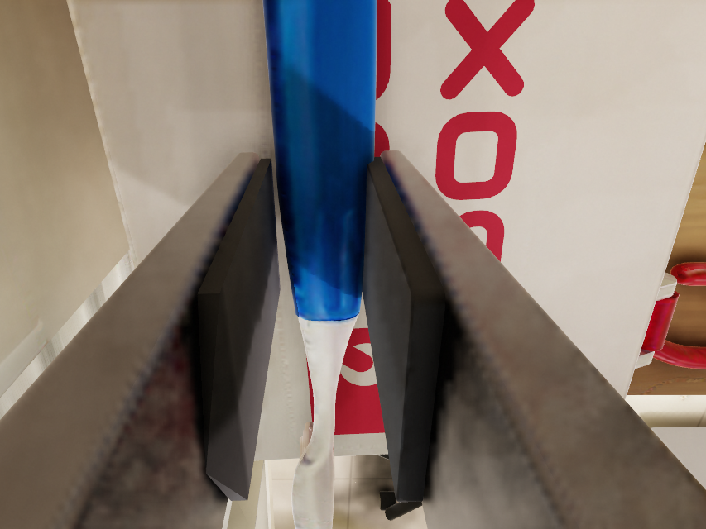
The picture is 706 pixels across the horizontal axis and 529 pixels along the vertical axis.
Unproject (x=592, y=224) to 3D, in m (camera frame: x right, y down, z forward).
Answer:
(0.060, -0.010, 0.121)

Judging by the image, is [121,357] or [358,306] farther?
[358,306]

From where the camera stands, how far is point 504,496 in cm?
2.9

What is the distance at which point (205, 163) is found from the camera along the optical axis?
10.8 cm

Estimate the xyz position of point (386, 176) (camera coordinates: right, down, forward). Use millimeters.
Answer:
(5, -14, 75)

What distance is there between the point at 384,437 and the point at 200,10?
0.128 metres

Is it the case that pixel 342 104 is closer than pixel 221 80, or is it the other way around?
pixel 342 104

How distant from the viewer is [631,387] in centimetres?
22.4

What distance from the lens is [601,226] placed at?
122 mm

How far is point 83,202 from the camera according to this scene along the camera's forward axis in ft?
0.877

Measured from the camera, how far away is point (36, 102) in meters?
0.221

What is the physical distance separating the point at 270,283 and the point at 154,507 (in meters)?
0.051

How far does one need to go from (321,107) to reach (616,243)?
0.090 m

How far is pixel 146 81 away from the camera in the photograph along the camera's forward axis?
3.89 inches

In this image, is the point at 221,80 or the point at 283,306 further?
the point at 283,306

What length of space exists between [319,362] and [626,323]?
9.2cm

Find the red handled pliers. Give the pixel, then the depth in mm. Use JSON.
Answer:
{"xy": [695, 359], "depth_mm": 205}

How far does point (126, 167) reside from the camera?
107mm
